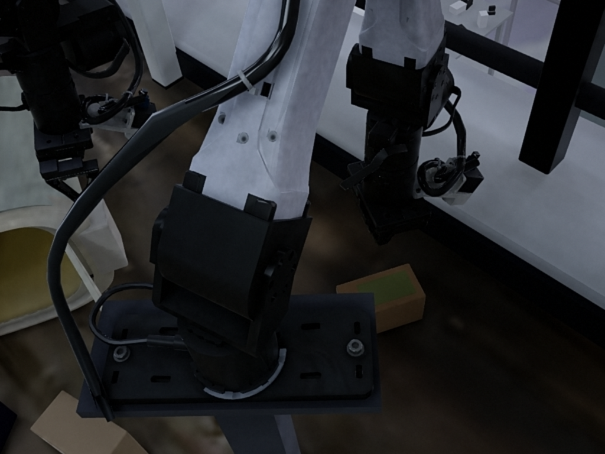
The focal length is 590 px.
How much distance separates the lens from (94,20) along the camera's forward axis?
666 mm

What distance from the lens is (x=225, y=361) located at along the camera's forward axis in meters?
0.39

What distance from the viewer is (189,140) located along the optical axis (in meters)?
1.16

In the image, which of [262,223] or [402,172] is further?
[402,172]

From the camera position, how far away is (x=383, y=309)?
0.82 metres

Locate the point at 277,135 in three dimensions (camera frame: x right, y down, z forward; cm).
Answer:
(-1.4, -5.0, 32.7)

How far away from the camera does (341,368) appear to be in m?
0.43

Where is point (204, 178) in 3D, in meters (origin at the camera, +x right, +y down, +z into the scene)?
(-0.057, -0.028, 0.345)

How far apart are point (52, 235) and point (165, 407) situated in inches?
26.88

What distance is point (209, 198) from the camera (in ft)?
1.12

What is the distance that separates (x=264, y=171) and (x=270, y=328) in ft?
0.34

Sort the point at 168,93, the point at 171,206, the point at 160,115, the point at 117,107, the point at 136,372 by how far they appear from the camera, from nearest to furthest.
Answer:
the point at 160,115, the point at 171,206, the point at 136,372, the point at 117,107, the point at 168,93

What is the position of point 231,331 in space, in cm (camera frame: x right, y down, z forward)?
(-4.4, 6.6, 37.3)

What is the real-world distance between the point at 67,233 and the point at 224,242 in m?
0.10

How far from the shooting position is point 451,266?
3.050 ft

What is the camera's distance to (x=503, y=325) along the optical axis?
861 mm

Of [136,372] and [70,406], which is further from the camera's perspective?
[70,406]

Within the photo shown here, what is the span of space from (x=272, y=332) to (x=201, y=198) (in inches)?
3.88

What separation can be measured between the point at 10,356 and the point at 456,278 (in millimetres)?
687

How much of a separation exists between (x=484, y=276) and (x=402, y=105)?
0.46 metres

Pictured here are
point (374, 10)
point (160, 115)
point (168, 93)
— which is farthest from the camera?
point (168, 93)

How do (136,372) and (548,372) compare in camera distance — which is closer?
(136,372)

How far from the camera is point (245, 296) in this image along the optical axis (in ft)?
1.10
